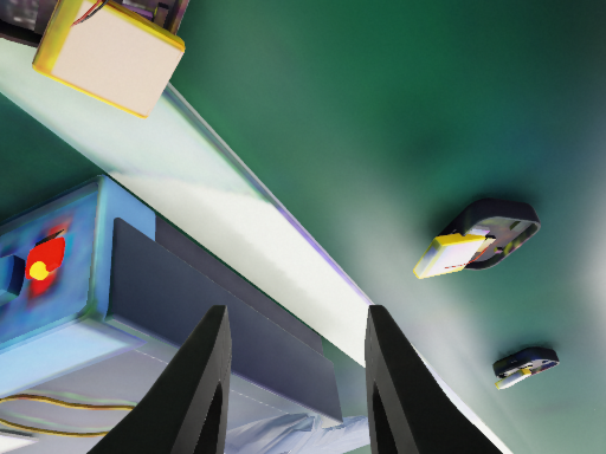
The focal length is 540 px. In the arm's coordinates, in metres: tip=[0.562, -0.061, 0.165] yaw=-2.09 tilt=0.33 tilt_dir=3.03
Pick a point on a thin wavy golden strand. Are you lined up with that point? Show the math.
Thin wavy golden strand: at (42, 399)
Going straight down, the gripper lands at: (255, 25)
Offset right in the picture: about -0.109 m
Offset up in the picture: about -0.128 m
Picture right, in the arm's axes = (cos(yaw), sin(yaw)) = (cos(-2.09), sin(-2.09)) = (-0.496, -0.868)
Picture up, in the arm's axes = (-sin(yaw), cos(yaw)) = (0.868, -0.496)
Move = offset right * picture right + offset up * picture up = -0.109 * (-0.496, -0.868) + (-0.128) * (0.868, -0.496) = (-0.057, 0.158) m
Target = tip + move = (0.562, -0.061) + (-0.057, 0.158) = (0.505, 0.097) m
Length of the move = sqrt((-0.057)^2 + 0.158^2) = 0.168 m
Lined up (within 0.02 m)? 0.168 >= 0.02, so no
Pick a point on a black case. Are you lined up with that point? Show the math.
Black case: at (483, 220)
Going straight down, the gripper lands at: (255, 25)
Offset right in the picture: about 0.101 m
Offset up in the picture: about -0.110 m
Picture right, in the arm's axes = (cos(yaw), sin(yaw)) = (cos(-2.09), sin(-2.09)) = (-0.496, -0.868)
Picture up, in the arm's axes = (-sin(yaw), cos(yaw)) = (0.868, -0.496)
Move = offset right * picture right + offset up * picture up = 0.101 * (-0.496, -0.868) + (-0.110) * (0.868, -0.496) = (-0.146, -0.033) m
Target = tip + move = (0.562, -0.061) + (-0.146, -0.033) = (0.416, -0.094) m
Length of the move = sqrt((-0.146)^2 + (-0.033)^2) = 0.150 m
Lined up (within 0.02 m)? 0.150 >= 0.02, so no
